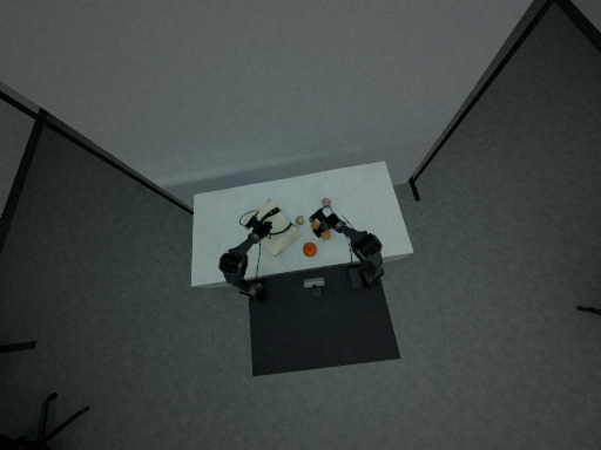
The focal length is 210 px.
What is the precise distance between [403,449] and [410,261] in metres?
1.38

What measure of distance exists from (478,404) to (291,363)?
157.8cm

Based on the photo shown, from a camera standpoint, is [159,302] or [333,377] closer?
[333,377]

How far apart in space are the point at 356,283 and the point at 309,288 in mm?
257

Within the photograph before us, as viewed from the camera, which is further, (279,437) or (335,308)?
(279,437)

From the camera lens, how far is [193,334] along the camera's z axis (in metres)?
1.96

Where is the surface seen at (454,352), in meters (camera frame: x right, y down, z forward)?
(1.227, 1.012, 1.694)

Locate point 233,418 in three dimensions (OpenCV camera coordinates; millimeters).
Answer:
(-545, 1569, 1721)

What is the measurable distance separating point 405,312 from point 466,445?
3.030ft

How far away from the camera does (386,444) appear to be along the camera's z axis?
156.4cm

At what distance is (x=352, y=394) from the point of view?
1683 millimetres

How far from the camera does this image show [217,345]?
6.262 ft

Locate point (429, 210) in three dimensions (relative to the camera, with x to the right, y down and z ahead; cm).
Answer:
(125.2, -14.3, 207.6)

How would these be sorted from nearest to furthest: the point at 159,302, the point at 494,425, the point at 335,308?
the point at 335,308 → the point at 494,425 → the point at 159,302

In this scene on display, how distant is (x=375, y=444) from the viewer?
1571 mm

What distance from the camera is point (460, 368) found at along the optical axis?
65.21 inches

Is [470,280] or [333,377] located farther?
[470,280]

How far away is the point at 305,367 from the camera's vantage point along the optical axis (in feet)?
3.50

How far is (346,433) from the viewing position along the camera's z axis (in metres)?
1.61

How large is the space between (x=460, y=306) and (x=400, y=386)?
0.81 metres

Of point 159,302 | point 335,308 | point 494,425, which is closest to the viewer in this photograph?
point 335,308

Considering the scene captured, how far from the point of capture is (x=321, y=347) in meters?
1.09

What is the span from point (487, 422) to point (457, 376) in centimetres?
31.3
